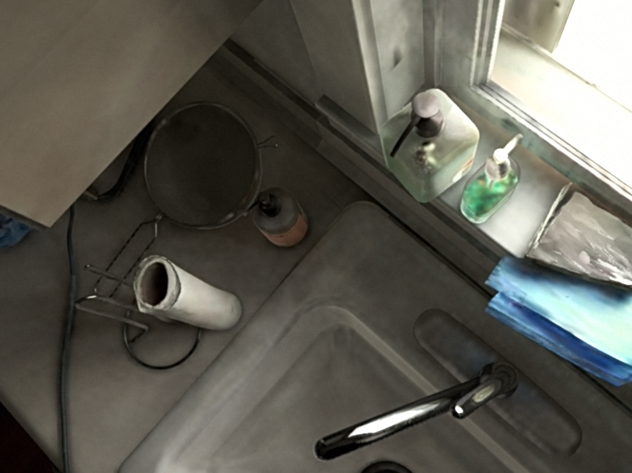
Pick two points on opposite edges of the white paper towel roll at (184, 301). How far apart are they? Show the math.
Real size ≈ 5.7 cm
Edges: (180, 320), (192, 275)
Apparent size = √((192 - 180)² + (320 - 275)²) = 47 px
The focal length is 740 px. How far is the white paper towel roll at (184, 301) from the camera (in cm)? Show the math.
Distance from the camera = focal length × real size / apparent size = 740 × 5.7 / 47 = 89.7 cm
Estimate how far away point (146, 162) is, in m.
1.156
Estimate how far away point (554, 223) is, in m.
0.790
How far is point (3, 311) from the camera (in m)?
1.175
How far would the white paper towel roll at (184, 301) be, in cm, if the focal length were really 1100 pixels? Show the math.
Distance from the camera = focal length × real size / apparent size = 1100 × 5.7 / 47 = 133.4 cm
